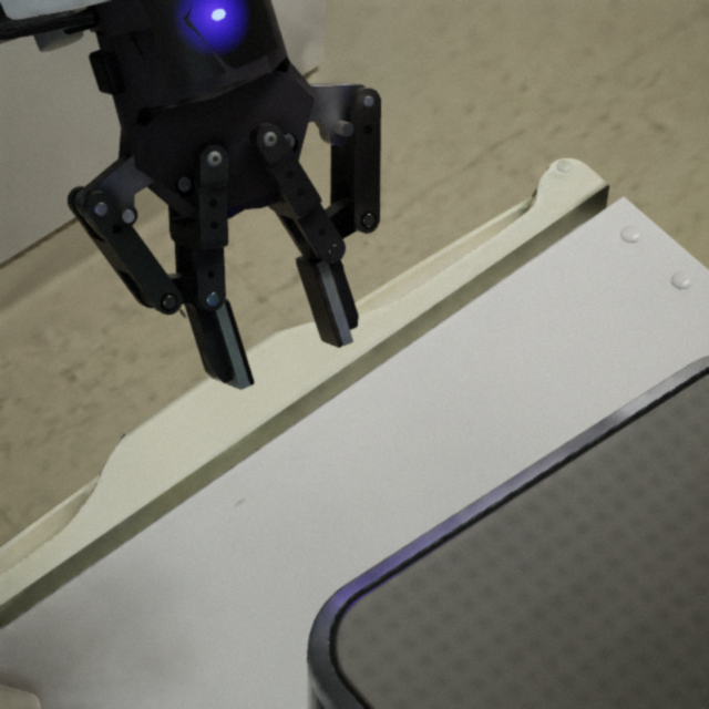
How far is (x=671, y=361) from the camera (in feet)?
4.472

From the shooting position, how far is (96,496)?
131.4 cm

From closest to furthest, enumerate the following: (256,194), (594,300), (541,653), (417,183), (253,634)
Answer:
(541,653)
(256,194)
(253,634)
(594,300)
(417,183)

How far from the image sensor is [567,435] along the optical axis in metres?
1.337

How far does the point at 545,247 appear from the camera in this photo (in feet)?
4.677

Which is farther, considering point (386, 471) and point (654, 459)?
point (386, 471)

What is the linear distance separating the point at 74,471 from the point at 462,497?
1040mm

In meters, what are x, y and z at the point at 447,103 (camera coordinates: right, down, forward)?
(0.085, -0.230, 2.559)

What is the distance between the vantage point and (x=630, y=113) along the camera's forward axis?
8.391 ft

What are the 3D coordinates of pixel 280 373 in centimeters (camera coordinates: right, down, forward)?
(-3.6, 0.9, 135.7)

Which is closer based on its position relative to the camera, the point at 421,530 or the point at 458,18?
the point at 421,530

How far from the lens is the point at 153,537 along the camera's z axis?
1.299 m

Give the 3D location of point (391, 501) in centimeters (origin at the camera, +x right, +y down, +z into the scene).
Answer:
(1.7, 6.9, 131.3)

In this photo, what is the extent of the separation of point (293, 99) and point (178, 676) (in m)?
0.283

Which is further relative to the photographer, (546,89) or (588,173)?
(546,89)

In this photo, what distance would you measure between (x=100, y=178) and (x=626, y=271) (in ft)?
1.205

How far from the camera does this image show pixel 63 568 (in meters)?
1.296

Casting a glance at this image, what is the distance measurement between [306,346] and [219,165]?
0.861 ft

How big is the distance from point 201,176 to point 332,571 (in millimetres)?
252

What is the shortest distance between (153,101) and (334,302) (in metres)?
0.121

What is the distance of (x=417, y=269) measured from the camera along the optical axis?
4.675 ft

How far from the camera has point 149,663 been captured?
1261 mm

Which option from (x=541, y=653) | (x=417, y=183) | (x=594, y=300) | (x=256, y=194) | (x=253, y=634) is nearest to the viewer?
(x=541, y=653)
